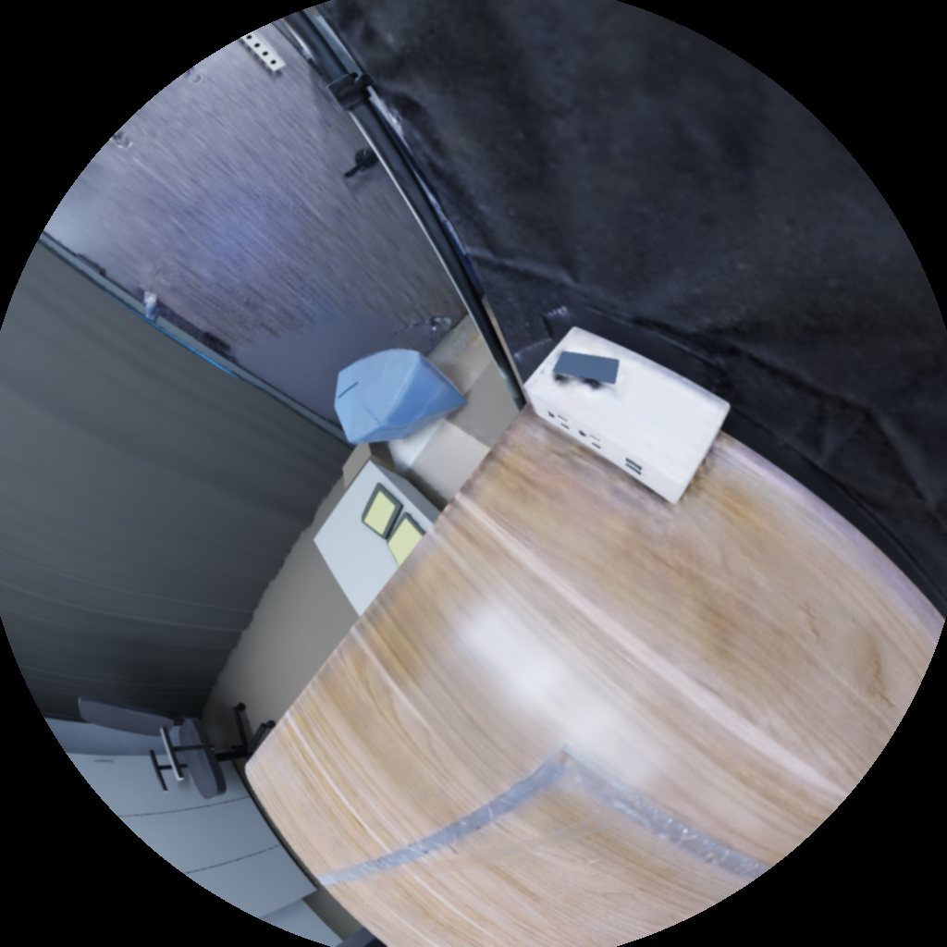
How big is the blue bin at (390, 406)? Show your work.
Real size ≈ 39.6 cm
Edge pixels: (340, 422), (436, 368)
Size in pixels = √((436 - 340)² + (422 - 368)²) = 110 px
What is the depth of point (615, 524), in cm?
23.3
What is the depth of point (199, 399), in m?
0.94
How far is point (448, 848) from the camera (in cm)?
17.7
